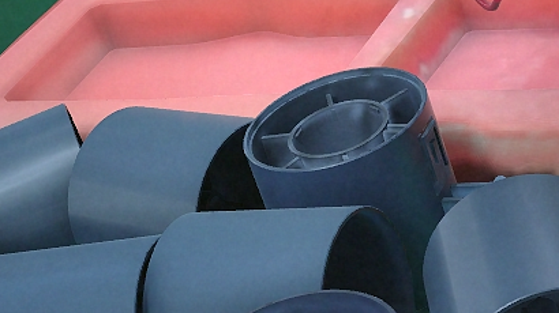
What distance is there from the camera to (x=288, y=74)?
648 mm

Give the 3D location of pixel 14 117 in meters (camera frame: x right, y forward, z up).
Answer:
(-0.089, 0.642, 0.013)

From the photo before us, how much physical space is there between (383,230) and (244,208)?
91mm

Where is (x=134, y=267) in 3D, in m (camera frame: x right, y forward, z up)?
(-0.037, 0.490, -0.029)

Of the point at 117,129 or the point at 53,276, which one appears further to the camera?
the point at 117,129

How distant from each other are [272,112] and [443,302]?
0.369 ft

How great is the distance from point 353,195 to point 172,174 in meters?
0.058

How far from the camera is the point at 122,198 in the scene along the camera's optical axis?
54.7cm

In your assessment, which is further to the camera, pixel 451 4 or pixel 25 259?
pixel 451 4

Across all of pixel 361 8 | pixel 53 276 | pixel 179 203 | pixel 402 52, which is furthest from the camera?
pixel 361 8

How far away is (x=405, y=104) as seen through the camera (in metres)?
0.538

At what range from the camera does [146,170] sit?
54.3cm

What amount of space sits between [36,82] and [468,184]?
20.6cm

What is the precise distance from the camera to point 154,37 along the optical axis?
27.48 inches

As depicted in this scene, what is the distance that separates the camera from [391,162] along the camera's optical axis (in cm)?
50.7

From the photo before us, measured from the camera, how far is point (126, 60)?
69.7 cm

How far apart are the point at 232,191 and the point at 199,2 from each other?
0.117 meters

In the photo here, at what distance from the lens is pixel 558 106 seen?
21.20 inches

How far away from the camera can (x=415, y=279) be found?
52.3cm

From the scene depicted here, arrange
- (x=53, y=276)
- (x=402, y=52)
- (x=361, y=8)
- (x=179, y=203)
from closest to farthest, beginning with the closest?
1. (x=53, y=276)
2. (x=179, y=203)
3. (x=402, y=52)
4. (x=361, y=8)

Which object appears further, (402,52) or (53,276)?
(402,52)

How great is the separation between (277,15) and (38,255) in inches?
7.47

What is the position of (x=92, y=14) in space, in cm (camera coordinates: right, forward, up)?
(-6.9, 70.2, 5.3)
